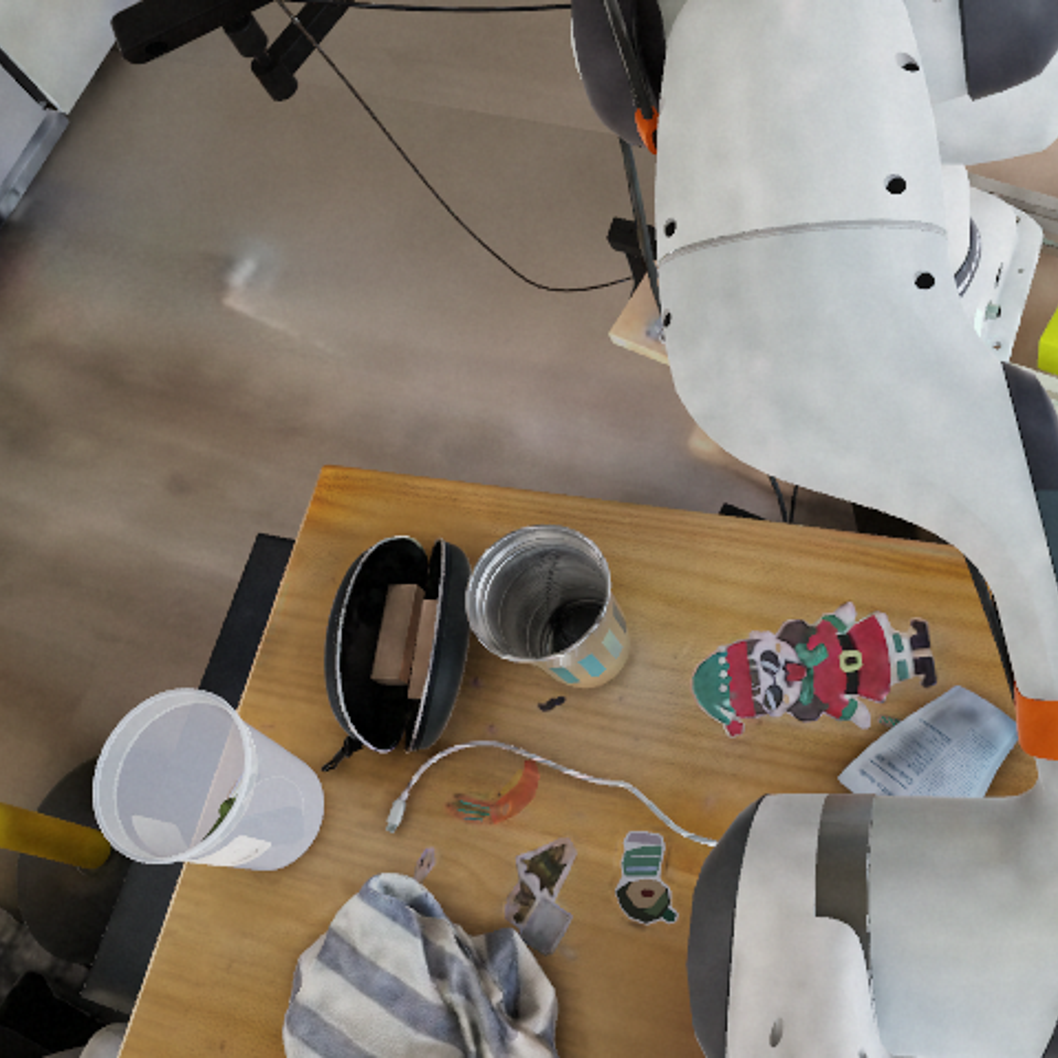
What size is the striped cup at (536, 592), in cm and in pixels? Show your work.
True span ≈ 11.9 cm
Edge pixels: (476, 566), (628, 632)
Span in the image = √((628 - 476)² + (632 - 566)²) = 166 px
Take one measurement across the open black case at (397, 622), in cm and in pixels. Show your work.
True span ≈ 16.0 cm
Edge pixels: (395, 746), (399, 535)
Span in the image = √((399 - 395)² + (746 - 535)²) = 211 px
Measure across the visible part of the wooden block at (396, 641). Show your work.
True span ≈ 7.8 cm
Edge pixels: (388, 685), (407, 584)
Span in the image = √((407 - 388)² + (685 - 584)²) = 103 px
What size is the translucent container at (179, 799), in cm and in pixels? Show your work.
True span ≈ 16.1 cm
Edge pixels: (94, 771), (321, 785)
Span in the image = √((321 - 94)² + (785 - 771)²) = 227 px
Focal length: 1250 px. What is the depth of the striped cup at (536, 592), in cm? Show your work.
Depth = focal length · true span / span in the image = 1250 · 11.9 / 166 = 89.6 cm
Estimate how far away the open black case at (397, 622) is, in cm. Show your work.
Depth = focal length · true span / span in the image = 1250 · 16.0 / 211 = 94.8 cm
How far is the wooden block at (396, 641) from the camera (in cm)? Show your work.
Depth = focal length · true span / span in the image = 1250 · 7.8 / 103 = 94.7 cm
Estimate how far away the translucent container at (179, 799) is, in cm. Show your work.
Depth = focal length · true span / span in the image = 1250 · 16.1 / 227 = 88.7 cm
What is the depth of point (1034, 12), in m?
0.495
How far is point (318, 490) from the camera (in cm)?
104.6
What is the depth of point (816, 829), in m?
0.470
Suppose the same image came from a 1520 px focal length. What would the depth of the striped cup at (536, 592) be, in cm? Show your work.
Depth = focal length · true span / span in the image = 1520 · 11.9 / 166 = 109.0 cm
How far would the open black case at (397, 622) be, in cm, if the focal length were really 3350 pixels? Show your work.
Depth = focal length · true span / span in the image = 3350 · 16.0 / 211 = 254.0 cm
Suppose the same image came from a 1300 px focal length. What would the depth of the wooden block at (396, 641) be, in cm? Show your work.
Depth = focal length · true span / span in the image = 1300 · 7.8 / 103 = 98.4 cm
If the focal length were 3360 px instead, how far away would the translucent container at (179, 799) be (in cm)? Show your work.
Depth = focal length · true span / span in the image = 3360 · 16.1 / 227 = 238.3 cm
